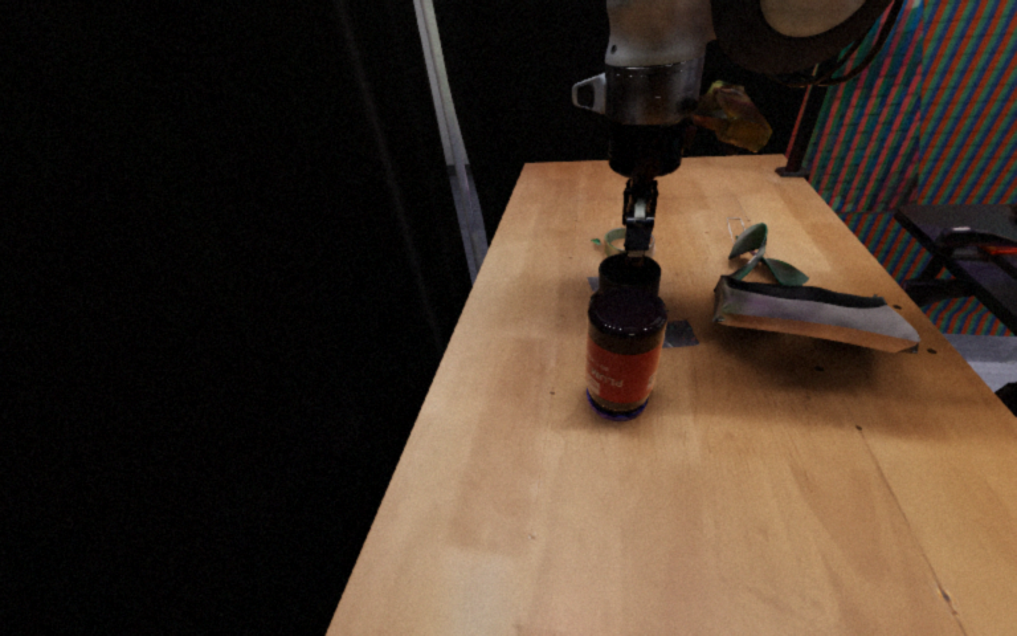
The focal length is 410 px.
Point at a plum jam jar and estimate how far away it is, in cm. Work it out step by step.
Pixel: (628, 358)
Opposite edges: (585, 349), (660, 353)
Size in the image = sqrt((660 - 585)**2 + (353 - 349)**2) = 75 px
Physical size ~ 6.9 cm
Depth = focal length * physical size / size in the image = 410 * 6.9 / 75 = 37.7 cm
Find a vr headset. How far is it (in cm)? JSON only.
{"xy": [882, 321], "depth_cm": 40.5}
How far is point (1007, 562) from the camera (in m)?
0.306
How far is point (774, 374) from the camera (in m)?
0.462
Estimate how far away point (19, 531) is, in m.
0.335
